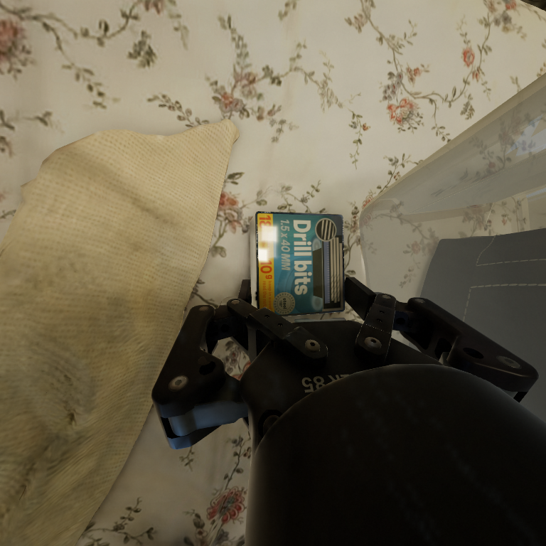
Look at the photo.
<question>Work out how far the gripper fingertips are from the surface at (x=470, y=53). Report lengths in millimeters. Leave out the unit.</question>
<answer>345</answer>
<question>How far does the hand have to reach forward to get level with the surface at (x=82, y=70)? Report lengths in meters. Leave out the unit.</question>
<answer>0.032</answer>
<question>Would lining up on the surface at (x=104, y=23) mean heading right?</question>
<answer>no</answer>
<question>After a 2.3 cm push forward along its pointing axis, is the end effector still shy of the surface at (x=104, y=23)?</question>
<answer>yes</answer>
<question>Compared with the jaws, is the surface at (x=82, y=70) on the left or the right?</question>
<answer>left</answer>
